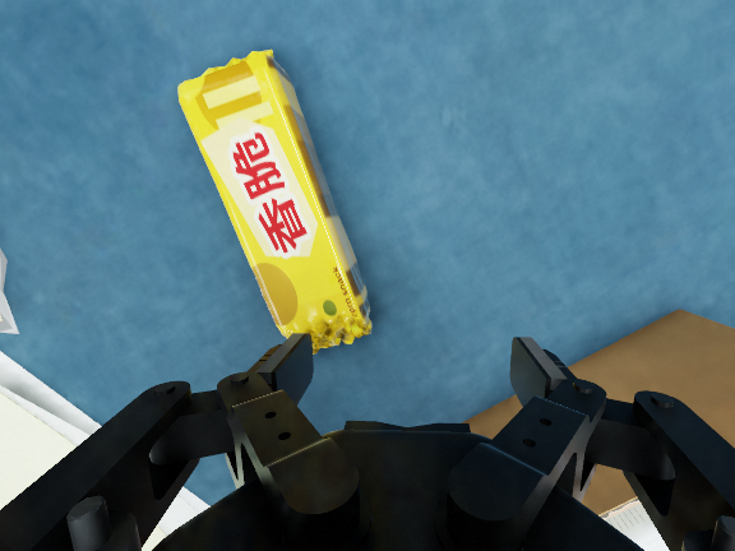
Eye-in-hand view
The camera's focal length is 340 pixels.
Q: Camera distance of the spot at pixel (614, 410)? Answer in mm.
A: about 88 mm
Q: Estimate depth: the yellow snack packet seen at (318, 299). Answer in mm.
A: about 221 mm
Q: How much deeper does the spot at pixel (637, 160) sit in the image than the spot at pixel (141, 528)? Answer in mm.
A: about 137 mm
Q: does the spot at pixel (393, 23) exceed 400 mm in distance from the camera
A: no
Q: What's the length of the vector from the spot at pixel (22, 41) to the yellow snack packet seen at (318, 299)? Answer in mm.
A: about 257 mm
